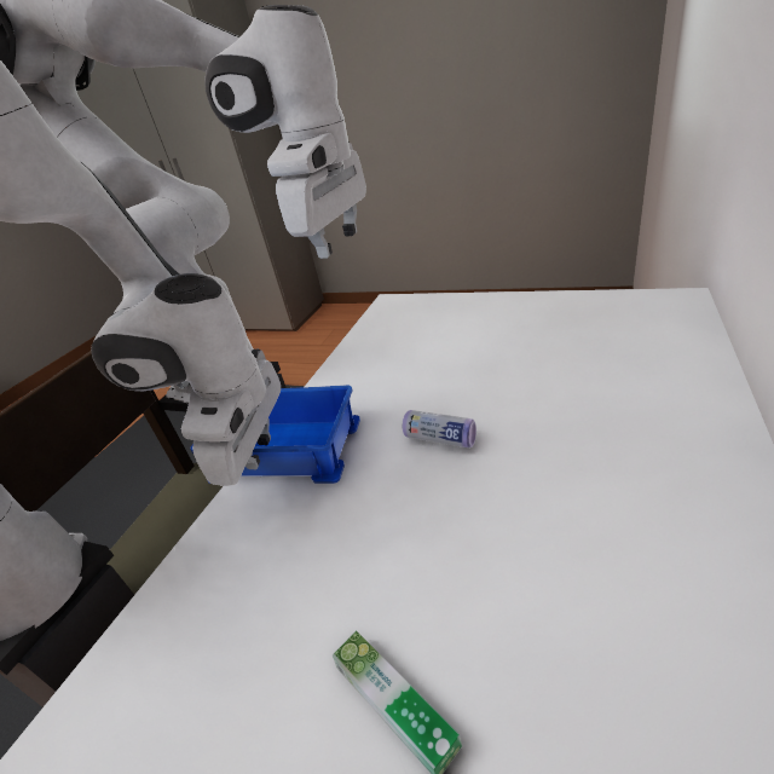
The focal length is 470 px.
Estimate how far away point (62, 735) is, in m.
0.50
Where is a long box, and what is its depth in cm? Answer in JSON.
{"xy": [417, 727], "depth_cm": 42.3}
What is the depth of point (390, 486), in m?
0.71
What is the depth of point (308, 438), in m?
0.83
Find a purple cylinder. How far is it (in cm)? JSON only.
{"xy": [437, 422], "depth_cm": 74.3}
